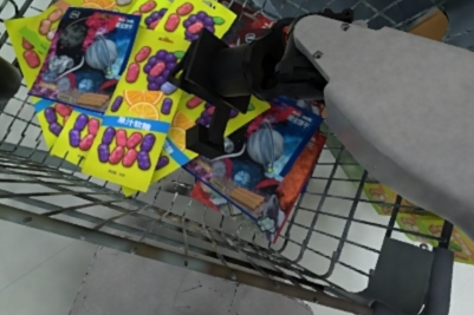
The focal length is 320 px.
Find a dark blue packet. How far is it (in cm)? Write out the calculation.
Position in the image: (62, 78)
Edge pixels: (66, 104), (108, 10)
Span in the image = √((108 − 66)² + (104 − 10)²) = 103 px
Actual span ≈ 15.8 cm
Distance from the camera = focal length × actual span ÷ span in the image = 320 × 15.8 ÷ 103 = 49.1 cm
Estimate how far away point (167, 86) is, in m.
0.46
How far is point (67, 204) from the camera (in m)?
0.89
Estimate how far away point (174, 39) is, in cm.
48.3
